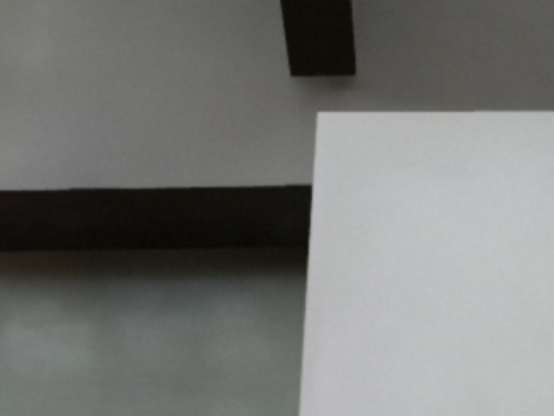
Checking: how far is the surface at (39, 410) from my camera right now? About 1.22 m
Checking: how far is the surface at (137, 350) from my camera right now? About 1.25 m
Checking: how far is the surface at (287, 196) from my camera right now? About 1.22 m
Checking: how far is the surface at (74, 17) from my camera right now? About 1.35 m
